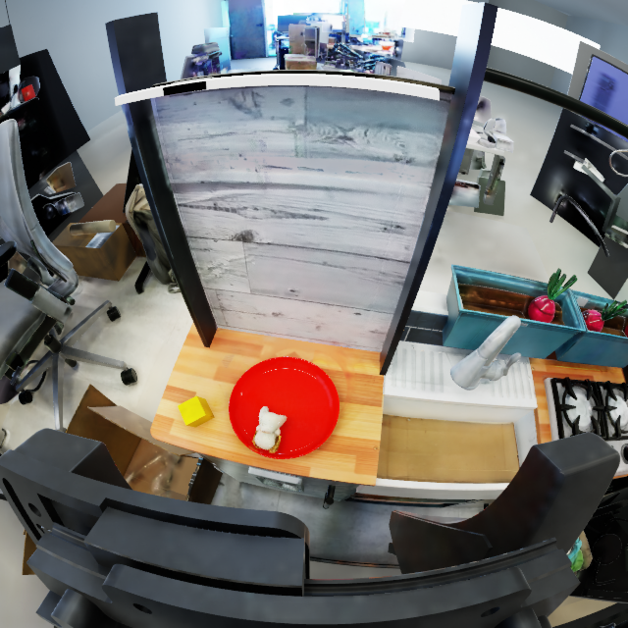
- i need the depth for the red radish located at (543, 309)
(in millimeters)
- Looks like 458 mm.
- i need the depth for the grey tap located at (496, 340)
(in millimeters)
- Looks like 366 mm.
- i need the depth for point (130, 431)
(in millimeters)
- Looks like 686 mm.
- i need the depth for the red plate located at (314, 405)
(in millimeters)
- Looks like 527 mm.
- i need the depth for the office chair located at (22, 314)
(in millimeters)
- Looks like 718 mm.
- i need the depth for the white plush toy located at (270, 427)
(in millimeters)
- Looks like 464 mm.
